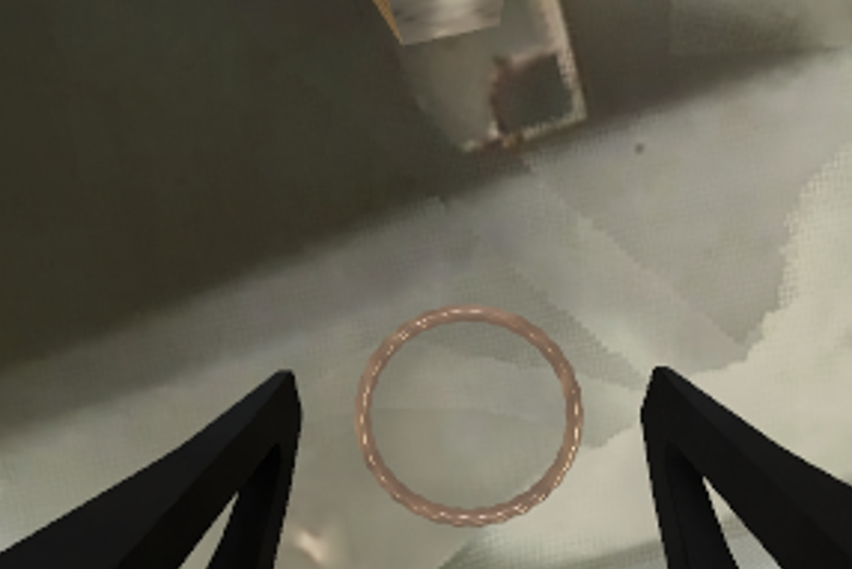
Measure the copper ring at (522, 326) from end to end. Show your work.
Physical span: about 5.5 cm
Opposite edges: (355, 415), (583, 415)
Span in the image = 583 - 355 = 228 px
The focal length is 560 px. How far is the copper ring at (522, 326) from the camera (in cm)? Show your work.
Depth = focal length * physical span / span in the image = 560 * 5.5 / 228 = 13.5 cm
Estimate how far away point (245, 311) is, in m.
0.141
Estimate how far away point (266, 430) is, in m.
0.100
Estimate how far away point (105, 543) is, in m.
0.063
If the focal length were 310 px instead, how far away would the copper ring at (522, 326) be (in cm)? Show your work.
Depth = focal length * physical span / span in the image = 310 * 5.5 / 228 = 7.5 cm
